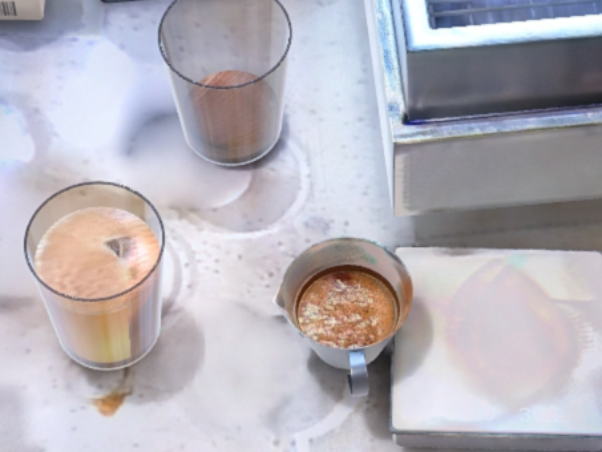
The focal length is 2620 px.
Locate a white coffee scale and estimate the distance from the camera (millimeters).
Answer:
(460,362), 1468 millimeters

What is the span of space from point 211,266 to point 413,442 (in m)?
0.167

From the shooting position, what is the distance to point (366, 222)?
154.4cm

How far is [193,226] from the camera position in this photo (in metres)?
1.546

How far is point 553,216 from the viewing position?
1544mm

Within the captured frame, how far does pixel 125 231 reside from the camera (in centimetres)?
145.7

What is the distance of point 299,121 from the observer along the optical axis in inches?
62.38

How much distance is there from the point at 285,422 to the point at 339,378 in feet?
0.136

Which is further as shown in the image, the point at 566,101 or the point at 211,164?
the point at 211,164

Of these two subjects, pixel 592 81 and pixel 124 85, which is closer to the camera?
pixel 592 81

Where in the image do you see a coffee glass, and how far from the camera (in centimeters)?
(113, 275), 144.2 centimeters

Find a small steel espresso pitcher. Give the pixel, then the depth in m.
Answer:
(335, 298), 1.481 m

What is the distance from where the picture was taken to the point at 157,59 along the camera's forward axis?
1612 millimetres

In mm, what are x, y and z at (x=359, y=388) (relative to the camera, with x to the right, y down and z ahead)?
(32, 89, 1436)

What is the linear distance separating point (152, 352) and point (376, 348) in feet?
0.444

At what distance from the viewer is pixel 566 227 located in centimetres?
153.9

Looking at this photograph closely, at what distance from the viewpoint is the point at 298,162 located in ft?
5.145

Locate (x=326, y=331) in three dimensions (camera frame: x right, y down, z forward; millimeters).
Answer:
(14, 59, 1469)

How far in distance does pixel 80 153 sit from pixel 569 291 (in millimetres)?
309
